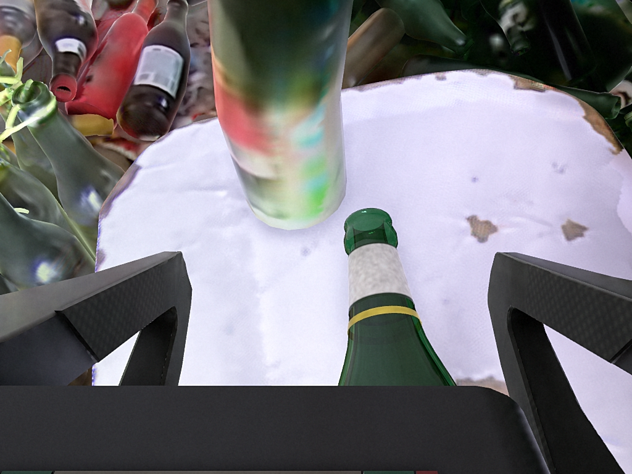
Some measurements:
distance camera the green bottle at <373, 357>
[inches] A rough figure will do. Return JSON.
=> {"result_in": 10}
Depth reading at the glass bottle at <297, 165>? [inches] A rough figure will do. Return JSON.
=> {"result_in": 12}
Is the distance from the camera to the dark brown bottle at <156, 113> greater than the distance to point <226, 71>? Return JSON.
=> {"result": true}
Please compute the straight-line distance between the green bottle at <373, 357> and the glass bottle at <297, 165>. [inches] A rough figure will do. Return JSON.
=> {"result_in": 4}
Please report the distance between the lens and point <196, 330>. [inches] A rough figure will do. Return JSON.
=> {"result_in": 13}
